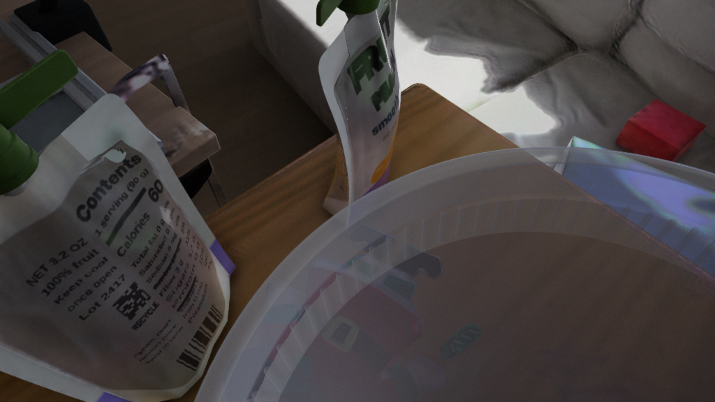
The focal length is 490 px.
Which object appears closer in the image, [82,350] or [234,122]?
[82,350]

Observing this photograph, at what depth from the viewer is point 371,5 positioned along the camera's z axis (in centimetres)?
17.1

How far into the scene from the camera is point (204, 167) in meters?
0.671

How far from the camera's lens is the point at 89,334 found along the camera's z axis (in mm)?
155

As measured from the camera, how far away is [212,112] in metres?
1.656

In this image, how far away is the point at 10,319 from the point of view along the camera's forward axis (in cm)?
13.7

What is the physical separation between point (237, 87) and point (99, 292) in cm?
167.2

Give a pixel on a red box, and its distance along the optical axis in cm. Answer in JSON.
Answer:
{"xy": [647, 130], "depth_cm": 99.7}

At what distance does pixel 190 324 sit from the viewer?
0.623ft

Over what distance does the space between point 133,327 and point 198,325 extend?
0.033m

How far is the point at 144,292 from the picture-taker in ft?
0.541

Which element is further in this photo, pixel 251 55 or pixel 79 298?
pixel 251 55

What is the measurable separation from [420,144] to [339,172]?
0.226 ft

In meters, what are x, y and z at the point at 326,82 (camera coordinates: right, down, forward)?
(-0.011, -0.040, 0.165)

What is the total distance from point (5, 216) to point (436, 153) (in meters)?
0.203

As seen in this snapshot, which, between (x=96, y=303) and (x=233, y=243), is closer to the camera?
(x=96, y=303)

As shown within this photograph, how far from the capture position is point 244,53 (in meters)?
1.843

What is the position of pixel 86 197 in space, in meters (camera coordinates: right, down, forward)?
(-0.082, -0.001, 0.147)
